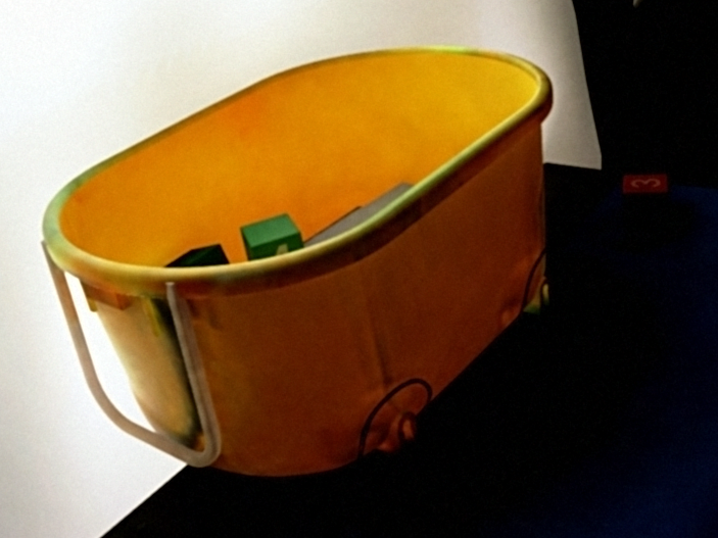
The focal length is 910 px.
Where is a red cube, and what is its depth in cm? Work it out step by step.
Pixel: (653, 204)
Opposite edges: (645, 174), (646, 230)
Size in pixels = √((646 − 645)² + (230 − 174)²) = 56 px
Physical size ≈ 4.0 cm
Distance from the camera = focal length × physical size ÷ size in pixels = 910 × 4.0 ÷ 56 = 65.0 cm
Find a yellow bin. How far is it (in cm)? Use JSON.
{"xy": [425, 285], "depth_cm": 43.6}
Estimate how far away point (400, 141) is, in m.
0.637
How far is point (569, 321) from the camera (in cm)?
54.3
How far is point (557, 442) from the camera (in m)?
0.451
